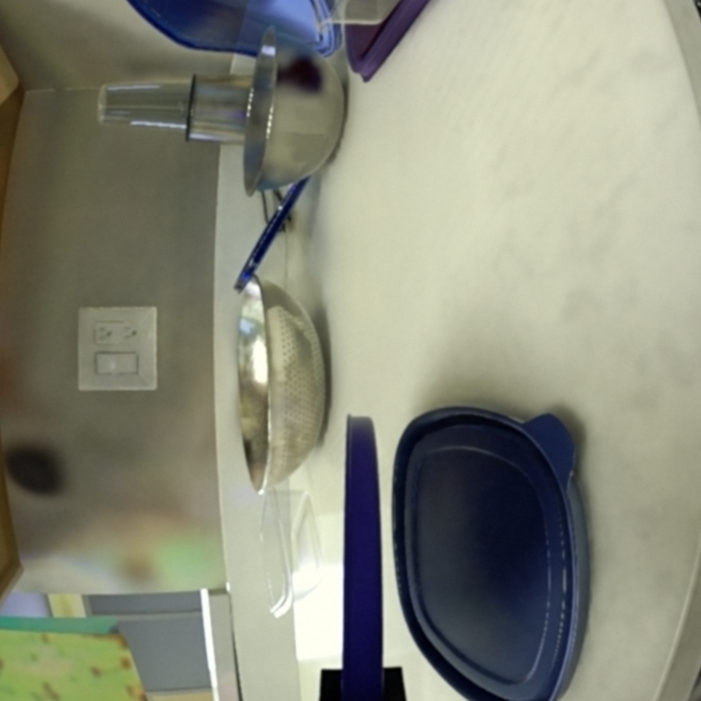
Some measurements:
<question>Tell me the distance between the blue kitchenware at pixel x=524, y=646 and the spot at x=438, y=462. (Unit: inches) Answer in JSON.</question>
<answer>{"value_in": 4.9}</answer>
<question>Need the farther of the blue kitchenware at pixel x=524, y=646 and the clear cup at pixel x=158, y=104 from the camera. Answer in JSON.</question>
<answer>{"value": "clear cup"}</answer>
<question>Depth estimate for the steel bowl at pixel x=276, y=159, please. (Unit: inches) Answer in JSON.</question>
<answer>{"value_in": 16.9}</answer>
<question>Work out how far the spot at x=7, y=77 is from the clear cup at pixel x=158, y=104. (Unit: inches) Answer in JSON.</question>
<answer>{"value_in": 10.6}</answer>
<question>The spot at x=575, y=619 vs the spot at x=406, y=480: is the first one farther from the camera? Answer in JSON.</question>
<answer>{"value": false}</answer>
